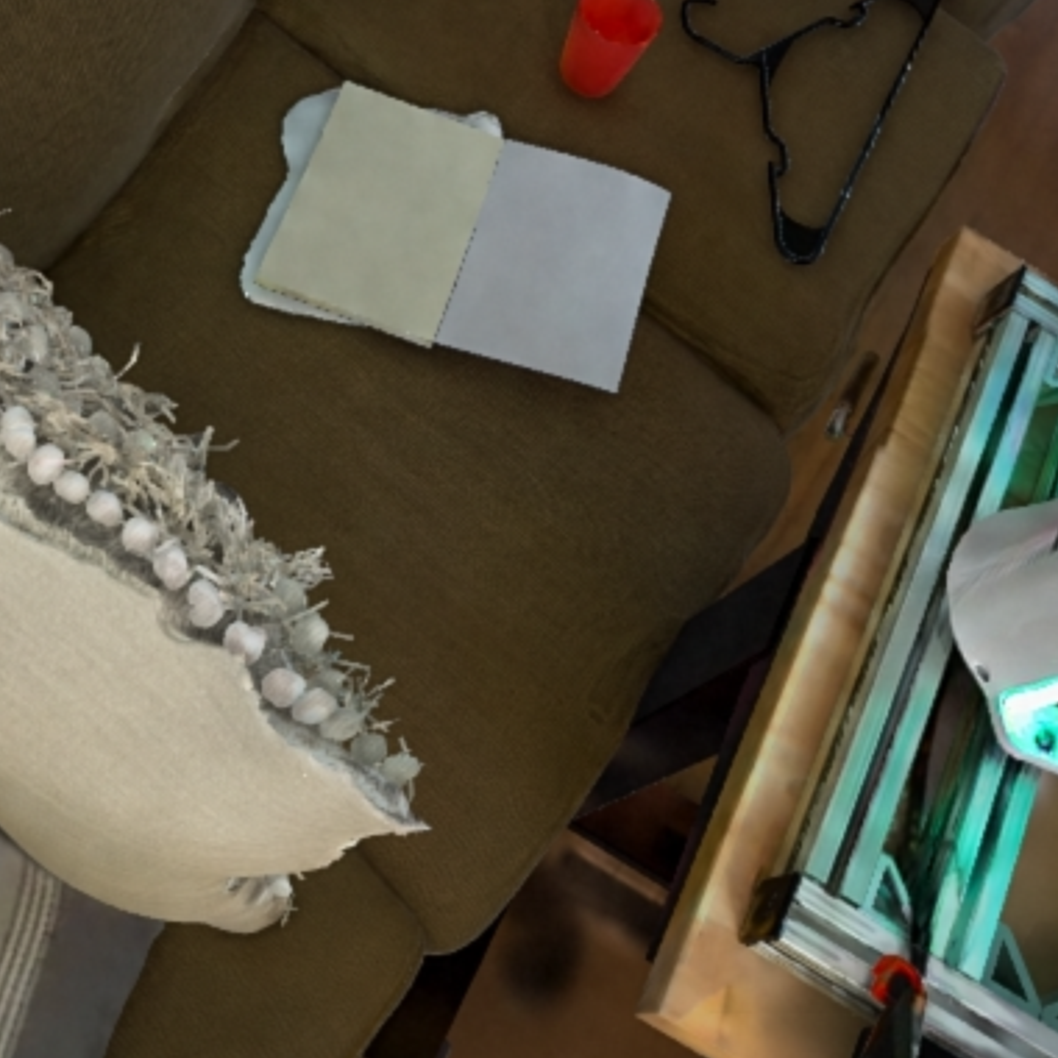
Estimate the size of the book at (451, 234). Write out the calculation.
True size ≈ 30.2 cm
Edge pixels: (298, 185), (642, 297)
Size in the image = sqrt((642 - 298)^2 + (297 - 185)^2) = 362 px
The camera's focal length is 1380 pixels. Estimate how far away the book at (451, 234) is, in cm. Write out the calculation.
Depth = focal length * true size / size in the image = 1380 * 30.2 / 362 = 115.1 cm
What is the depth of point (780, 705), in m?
0.806
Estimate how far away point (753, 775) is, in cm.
78.5
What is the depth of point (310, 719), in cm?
55.8
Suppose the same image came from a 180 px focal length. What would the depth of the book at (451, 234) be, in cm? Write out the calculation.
Depth = focal length * true size / size in the image = 180 * 30.2 / 362 = 15.0 cm
